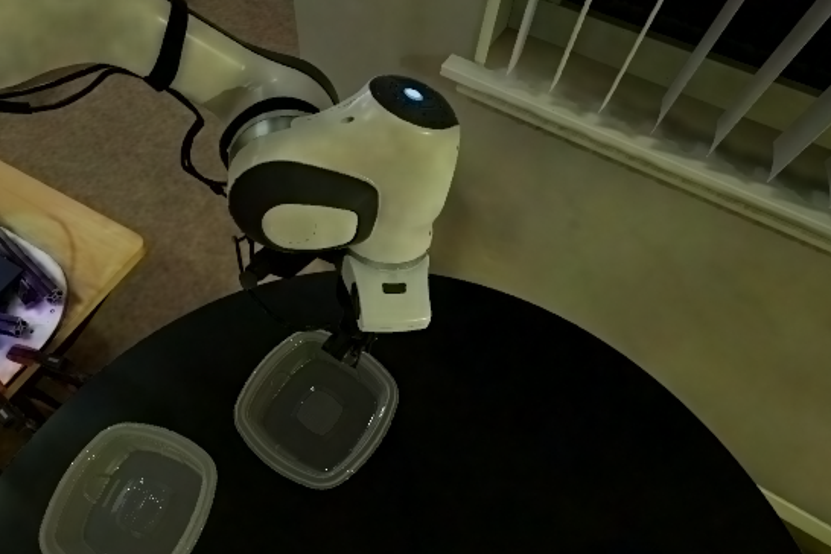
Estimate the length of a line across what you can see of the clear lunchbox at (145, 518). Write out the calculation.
Real size: about 17.4 cm
Edge pixels: (62, 477), (194, 543)
Apparent size = sqrt((194 - 62)^2 + (543 - 477)^2) = 148 px
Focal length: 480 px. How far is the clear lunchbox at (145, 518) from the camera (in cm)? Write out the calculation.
Depth = focal length * real size / apparent size = 480 * 17.4 / 148 = 56.4 cm
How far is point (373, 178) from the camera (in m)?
0.351
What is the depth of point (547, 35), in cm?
81.5
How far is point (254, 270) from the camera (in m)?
0.454
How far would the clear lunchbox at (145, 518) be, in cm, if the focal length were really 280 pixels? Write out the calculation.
Depth = focal length * real size / apparent size = 280 * 17.4 / 148 = 32.9 cm
